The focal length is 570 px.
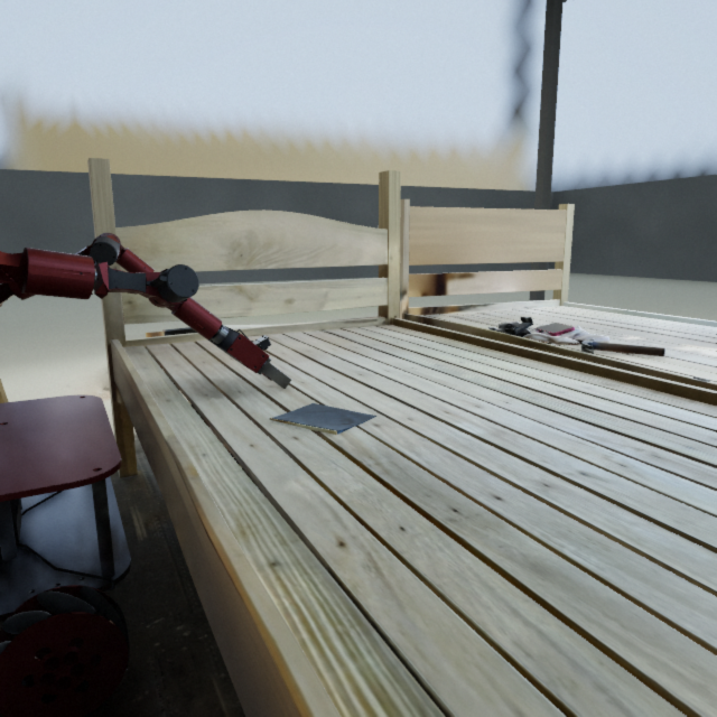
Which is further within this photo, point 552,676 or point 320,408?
point 320,408

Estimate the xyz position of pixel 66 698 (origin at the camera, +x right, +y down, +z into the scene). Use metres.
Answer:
(-0.407, 0.474, 0.790)

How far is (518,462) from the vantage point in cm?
77.2

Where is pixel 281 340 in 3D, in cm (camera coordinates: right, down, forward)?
(-23.4, -5.6, 172.2)

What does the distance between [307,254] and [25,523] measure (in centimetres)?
110.9

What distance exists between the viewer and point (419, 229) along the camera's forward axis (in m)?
2.48

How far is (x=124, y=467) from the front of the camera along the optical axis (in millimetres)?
1687

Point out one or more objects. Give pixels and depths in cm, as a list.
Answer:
- hammer (599, 345): 171.2 cm
- dark blue-grey square sheet (304, 418): 95.7 cm

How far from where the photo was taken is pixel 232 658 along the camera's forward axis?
49.9 centimetres

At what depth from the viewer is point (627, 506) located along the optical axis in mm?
641

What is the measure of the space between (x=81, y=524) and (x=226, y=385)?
0.38 metres

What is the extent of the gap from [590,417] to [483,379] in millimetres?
299

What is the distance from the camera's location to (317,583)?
499mm

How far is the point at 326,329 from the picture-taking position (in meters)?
1.92

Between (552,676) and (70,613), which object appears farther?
(70,613)

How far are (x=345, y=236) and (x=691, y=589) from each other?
1566 millimetres

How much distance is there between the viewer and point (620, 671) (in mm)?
398

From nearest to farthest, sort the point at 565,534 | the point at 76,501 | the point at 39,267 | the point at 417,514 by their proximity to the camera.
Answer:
1. the point at 565,534
2. the point at 417,514
3. the point at 39,267
4. the point at 76,501
